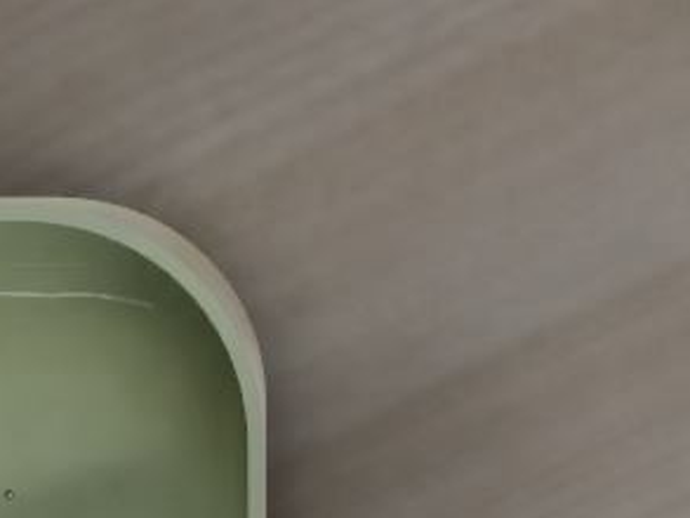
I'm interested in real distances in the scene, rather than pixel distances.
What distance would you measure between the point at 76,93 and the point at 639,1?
0.06 m

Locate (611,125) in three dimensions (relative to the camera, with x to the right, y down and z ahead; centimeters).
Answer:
(2.7, -1.3, 15.8)

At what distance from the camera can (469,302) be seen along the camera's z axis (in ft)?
0.52

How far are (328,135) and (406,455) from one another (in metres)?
0.03

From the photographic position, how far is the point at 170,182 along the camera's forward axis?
0.16m

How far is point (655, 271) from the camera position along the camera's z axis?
0.16 metres

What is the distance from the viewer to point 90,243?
0.14 m

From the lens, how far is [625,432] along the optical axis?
159mm

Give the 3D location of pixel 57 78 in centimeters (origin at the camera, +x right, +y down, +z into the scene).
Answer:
(-2.9, -1.8, 15.6)

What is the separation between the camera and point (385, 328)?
158 millimetres

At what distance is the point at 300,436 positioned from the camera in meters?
0.16

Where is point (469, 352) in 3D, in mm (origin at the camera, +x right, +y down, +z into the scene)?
(13, 10, 158)

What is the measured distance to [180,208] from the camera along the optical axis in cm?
15.7

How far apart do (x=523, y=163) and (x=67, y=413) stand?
5.2cm

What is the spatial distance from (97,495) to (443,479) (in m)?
0.04

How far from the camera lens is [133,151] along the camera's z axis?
0.16m
